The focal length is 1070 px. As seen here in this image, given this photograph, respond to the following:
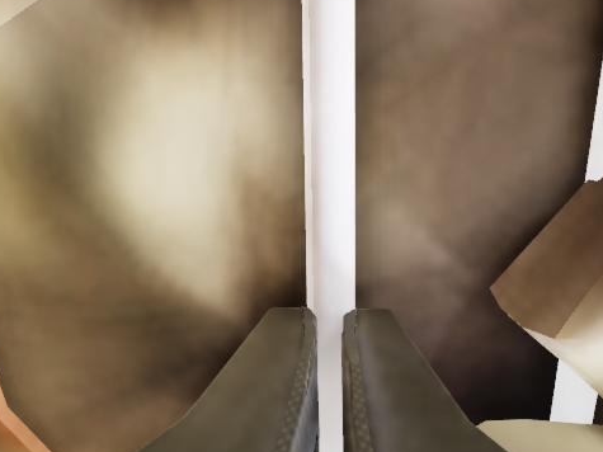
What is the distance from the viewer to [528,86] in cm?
10.9

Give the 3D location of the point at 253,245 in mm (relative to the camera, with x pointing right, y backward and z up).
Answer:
(-5, -119, -2)

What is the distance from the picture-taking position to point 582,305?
105 mm

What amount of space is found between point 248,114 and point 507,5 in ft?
0.094

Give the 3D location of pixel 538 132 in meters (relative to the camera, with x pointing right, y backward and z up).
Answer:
(0.024, -0.110, 0.010)

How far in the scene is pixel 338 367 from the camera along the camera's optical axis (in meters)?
0.114

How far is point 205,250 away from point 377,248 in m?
0.019

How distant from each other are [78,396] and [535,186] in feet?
0.192

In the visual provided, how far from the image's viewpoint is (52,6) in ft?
0.353

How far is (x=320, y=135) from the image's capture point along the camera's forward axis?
102 millimetres

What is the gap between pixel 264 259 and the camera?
0.119 meters

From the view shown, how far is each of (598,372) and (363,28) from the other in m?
0.043

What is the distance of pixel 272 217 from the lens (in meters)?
0.117

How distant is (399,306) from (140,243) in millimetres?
29

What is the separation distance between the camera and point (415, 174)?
0.112 metres

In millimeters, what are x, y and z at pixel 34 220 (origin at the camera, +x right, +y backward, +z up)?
(-28, -117, 1)

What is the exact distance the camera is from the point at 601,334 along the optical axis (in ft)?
0.344
